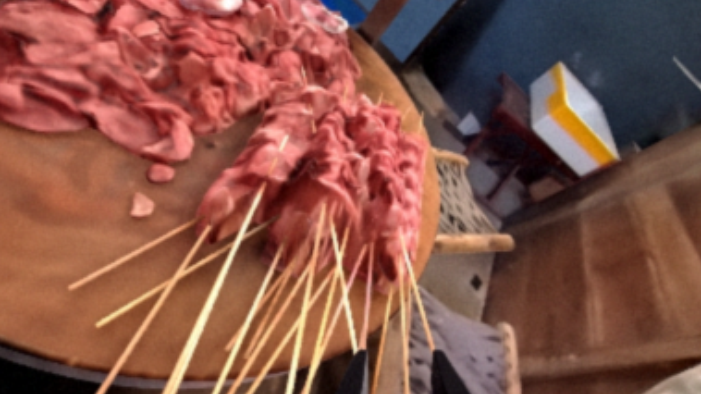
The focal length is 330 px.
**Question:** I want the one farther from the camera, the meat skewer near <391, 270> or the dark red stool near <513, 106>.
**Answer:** dark red stool

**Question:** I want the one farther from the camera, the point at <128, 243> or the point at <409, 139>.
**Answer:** point at <409, 139>

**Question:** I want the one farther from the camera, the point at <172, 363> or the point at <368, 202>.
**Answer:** point at <368, 202>

